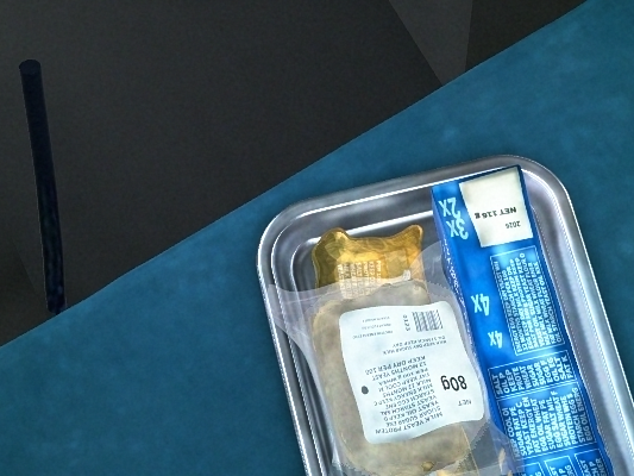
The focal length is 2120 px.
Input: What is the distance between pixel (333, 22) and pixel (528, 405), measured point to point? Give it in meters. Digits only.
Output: 0.9
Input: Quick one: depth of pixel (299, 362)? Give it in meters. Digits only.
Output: 1.2
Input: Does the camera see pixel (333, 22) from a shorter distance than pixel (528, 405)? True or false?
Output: False
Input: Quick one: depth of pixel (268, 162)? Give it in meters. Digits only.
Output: 1.9
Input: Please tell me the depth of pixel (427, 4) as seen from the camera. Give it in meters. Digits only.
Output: 1.6
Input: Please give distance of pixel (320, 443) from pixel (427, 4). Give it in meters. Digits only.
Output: 0.5
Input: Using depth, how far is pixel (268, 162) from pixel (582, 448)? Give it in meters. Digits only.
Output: 0.8
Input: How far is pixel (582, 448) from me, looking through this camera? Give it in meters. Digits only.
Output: 1.2
